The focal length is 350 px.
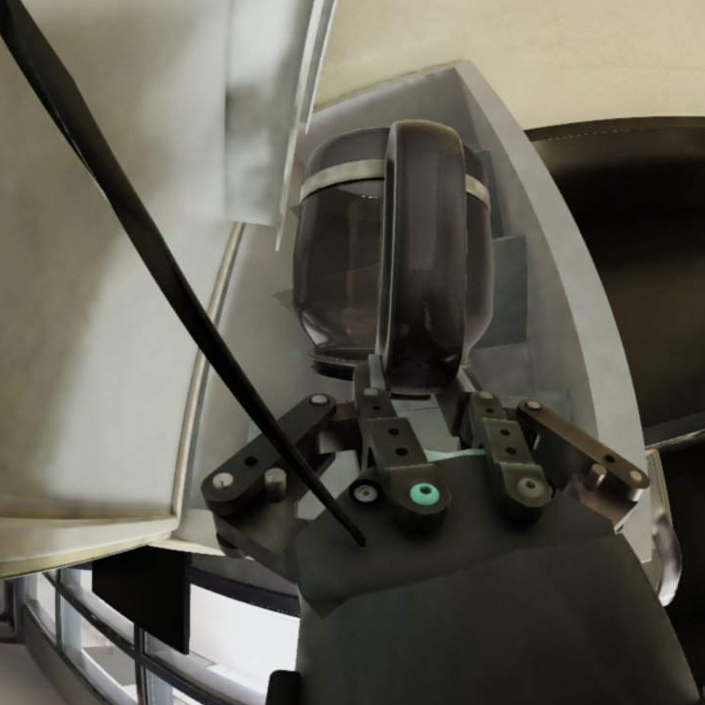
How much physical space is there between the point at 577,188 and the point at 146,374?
998 mm

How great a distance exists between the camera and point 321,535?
2.70 inches

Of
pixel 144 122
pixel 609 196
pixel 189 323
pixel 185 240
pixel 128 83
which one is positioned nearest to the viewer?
pixel 189 323

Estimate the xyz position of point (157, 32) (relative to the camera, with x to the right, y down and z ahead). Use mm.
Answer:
(-108, -181, 117)

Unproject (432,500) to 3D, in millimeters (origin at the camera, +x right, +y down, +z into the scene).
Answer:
(17, 31, 67)

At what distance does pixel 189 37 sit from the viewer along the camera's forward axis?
0.507 ft

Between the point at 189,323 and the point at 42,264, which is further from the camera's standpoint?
the point at 42,264

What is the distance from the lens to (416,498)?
0.067 meters

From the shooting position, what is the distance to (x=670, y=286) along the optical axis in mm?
643

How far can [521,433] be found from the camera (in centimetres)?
9.5

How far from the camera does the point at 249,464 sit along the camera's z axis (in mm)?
87

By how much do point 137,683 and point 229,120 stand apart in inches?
76.66

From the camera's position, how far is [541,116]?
613 millimetres

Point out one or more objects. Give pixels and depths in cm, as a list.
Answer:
- glass coffee pot [425,237]: 12.7 cm

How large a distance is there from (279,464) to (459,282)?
9.3 cm

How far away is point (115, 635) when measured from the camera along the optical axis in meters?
0.981

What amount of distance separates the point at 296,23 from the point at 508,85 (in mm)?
596

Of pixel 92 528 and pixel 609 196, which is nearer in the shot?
pixel 92 528
